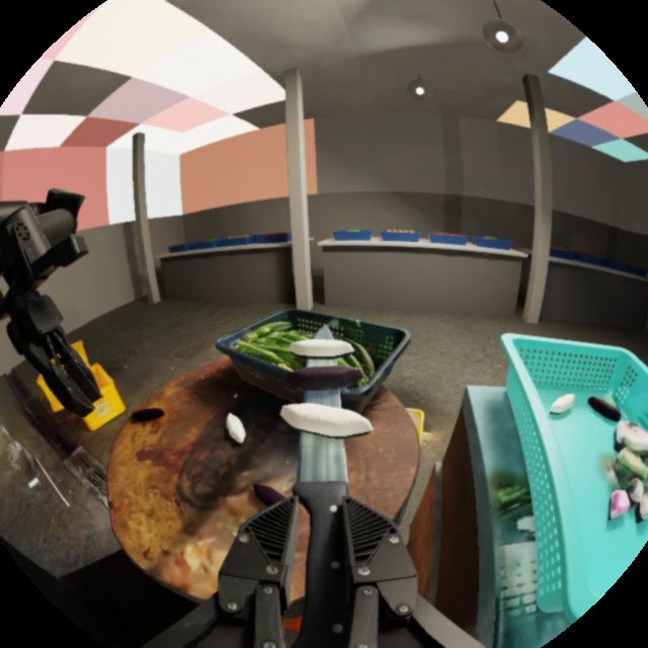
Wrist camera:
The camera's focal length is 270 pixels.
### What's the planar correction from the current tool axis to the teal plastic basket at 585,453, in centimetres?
Right 34.5 cm, down 5.3 cm

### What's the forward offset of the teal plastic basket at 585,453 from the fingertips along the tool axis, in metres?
About 0.078 m

